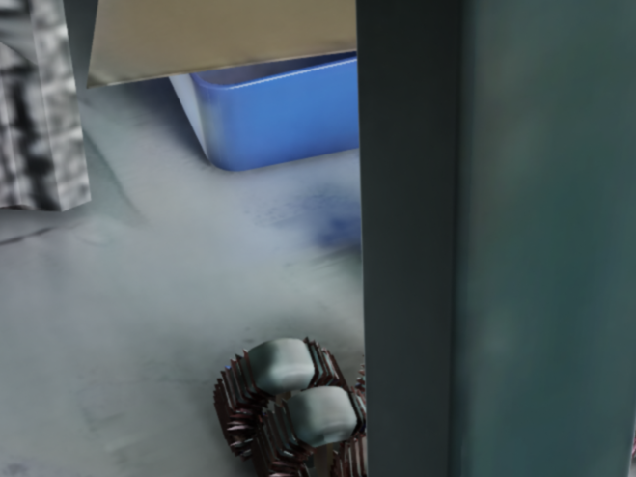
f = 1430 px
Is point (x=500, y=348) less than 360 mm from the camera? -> yep
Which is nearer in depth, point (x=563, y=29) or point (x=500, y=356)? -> point (x=563, y=29)
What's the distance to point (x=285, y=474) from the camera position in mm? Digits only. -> 361
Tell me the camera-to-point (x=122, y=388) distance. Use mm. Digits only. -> 423
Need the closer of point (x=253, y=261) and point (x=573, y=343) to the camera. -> point (x=573, y=343)
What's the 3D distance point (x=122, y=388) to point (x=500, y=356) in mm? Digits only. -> 206
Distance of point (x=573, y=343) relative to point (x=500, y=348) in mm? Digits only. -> 16
